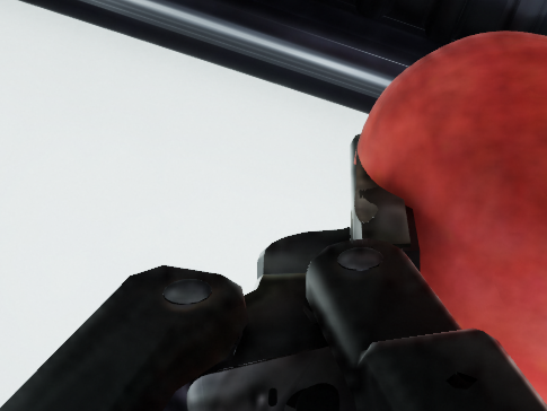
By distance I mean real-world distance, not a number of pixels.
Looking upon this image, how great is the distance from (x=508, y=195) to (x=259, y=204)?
0.154m

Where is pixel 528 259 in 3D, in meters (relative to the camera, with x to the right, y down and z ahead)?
(0.029, 0.006, 0.134)

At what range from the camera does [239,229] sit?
0.289 metres

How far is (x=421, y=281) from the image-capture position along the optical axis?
0.121 m

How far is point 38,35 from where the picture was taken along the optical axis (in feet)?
0.878

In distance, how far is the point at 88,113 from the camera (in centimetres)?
27.5

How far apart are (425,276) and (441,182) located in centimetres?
1.2

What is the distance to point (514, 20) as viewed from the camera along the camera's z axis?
26.8 centimetres

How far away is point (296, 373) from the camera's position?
0.121 meters

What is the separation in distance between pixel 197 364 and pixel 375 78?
5.41 inches

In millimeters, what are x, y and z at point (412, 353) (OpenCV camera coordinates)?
(12, 13, 102)

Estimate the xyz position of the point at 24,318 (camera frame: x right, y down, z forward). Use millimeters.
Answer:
(-62, 28, 296)

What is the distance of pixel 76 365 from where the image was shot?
11.0cm

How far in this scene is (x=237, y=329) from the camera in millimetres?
121

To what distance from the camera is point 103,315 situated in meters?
0.118

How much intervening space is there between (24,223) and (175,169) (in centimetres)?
3.9
